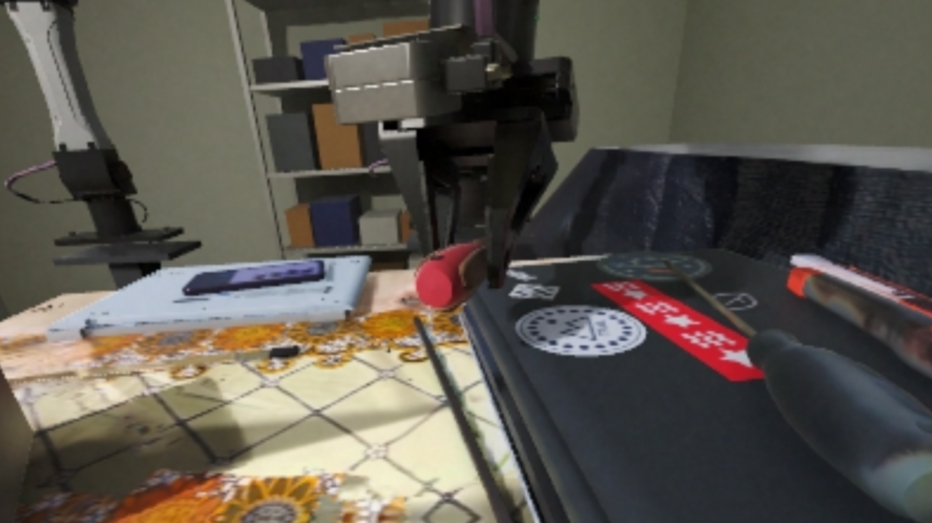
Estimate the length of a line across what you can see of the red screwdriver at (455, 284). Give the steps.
Real span ≈ 2.8 cm
Edges: (447, 248), (461, 305)
Apparent span = √((461 − 447)² + (305 − 248)²) = 59 px
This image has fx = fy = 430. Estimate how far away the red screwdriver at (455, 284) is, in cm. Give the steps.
Distance = focal length × real span ÷ apparent span = 430 × 2.8 ÷ 59 = 20.4 cm
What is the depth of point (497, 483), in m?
0.234
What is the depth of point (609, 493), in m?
0.149
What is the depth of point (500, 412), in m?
0.261
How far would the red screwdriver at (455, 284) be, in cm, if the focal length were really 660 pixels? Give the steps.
Distance = focal length × real span ÷ apparent span = 660 × 2.8 ÷ 59 = 31.3 cm
